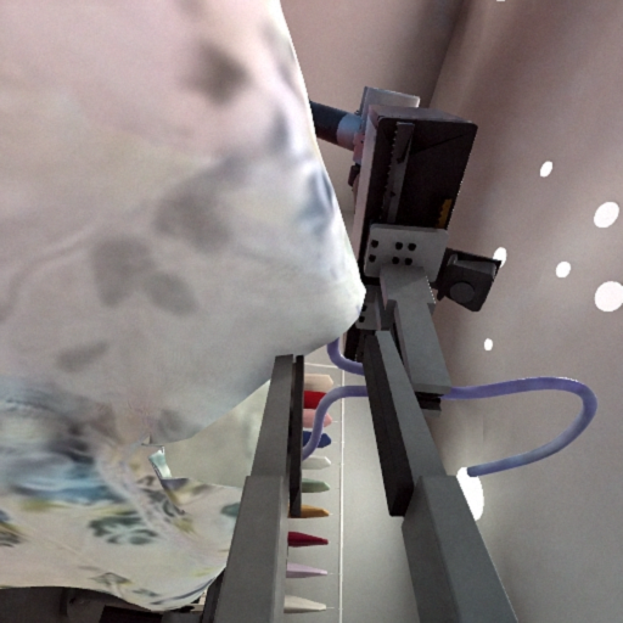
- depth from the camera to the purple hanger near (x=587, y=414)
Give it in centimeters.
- That's 12.3 centimeters.
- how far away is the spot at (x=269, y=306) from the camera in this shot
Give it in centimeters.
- About 7.9 centimeters from the camera.
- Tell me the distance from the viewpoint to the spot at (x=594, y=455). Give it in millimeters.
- Depth: 1487 millimeters.
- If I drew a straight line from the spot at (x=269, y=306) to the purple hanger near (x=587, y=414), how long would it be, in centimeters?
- The distance is about 12.7 centimeters.
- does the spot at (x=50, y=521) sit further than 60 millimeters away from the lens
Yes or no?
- Yes.
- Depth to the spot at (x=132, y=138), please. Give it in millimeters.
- The camera is 60 millimeters from the spot at (x=132, y=138).
